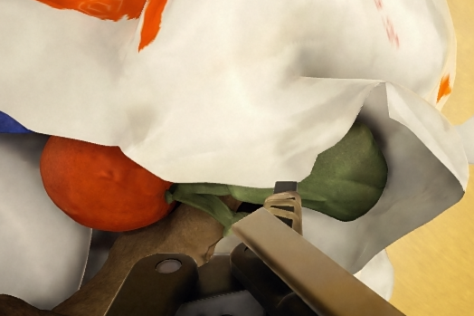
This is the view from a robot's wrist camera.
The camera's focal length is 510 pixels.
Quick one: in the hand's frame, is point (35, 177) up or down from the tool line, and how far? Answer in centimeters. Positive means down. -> 4.5
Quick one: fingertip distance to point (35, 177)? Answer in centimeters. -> 22.9
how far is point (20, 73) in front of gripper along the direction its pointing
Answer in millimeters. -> 69
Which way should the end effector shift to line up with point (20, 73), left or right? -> left
